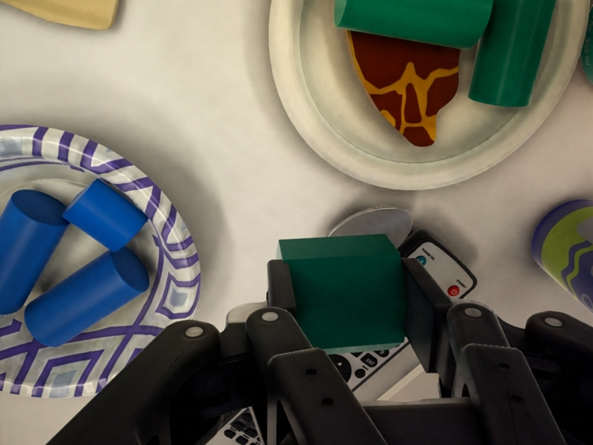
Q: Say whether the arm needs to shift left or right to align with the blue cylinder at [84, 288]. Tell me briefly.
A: Left, that's it.
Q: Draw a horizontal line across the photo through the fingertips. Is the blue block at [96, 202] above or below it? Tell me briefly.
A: The blue block at [96, 202] appears above the fingertips in the photo.
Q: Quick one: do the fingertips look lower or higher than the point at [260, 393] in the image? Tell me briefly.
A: The fingertips are higher in the image.
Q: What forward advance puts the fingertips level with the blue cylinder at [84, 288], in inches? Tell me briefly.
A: 3.2 inches or so.
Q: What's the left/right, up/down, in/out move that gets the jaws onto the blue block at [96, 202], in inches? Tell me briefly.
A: 4.0 inches left, 0.4 inches up and 2.8 inches forward in the gripper frame.
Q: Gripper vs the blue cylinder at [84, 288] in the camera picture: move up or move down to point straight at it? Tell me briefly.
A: Move down in the image.
